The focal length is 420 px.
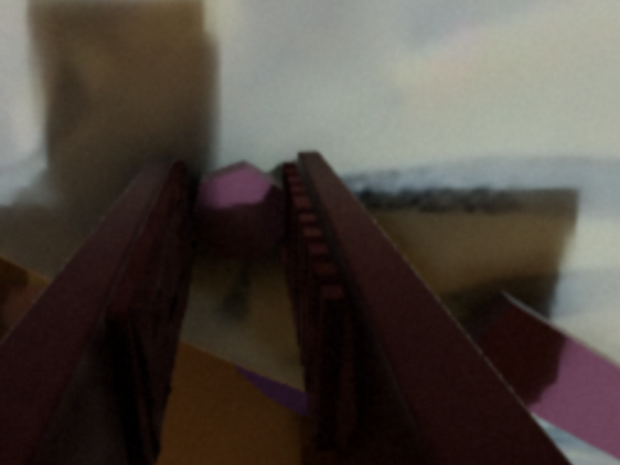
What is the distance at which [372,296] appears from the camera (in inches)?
1.51

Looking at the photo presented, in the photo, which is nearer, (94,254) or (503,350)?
(94,254)

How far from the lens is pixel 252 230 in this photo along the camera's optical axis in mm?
75

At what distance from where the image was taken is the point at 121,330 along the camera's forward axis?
0.117 ft

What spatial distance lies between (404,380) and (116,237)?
1.29 inches

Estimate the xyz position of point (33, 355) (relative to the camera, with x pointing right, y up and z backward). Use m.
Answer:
(-0.021, -0.009, -0.029)

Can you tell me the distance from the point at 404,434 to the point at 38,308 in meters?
0.030

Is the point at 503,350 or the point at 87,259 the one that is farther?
the point at 503,350

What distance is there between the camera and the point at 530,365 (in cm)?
10.2

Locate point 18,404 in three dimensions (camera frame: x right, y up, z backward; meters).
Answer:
(-0.019, -0.011, -0.025)

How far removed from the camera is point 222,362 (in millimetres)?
798

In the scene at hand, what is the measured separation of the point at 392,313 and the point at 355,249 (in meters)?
0.010

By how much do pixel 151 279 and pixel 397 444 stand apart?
27mm

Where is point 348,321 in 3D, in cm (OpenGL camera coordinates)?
(0.3, -0.8, -4.0)

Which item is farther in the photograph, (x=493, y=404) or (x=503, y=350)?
(x=503, y=350)

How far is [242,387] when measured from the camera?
76.5 centimetres

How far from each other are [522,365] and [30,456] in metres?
0.100

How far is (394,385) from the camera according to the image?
0.031 metres

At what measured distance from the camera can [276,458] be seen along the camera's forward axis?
26.39 inches

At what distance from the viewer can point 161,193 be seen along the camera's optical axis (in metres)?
0.058

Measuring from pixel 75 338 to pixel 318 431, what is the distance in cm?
2.8
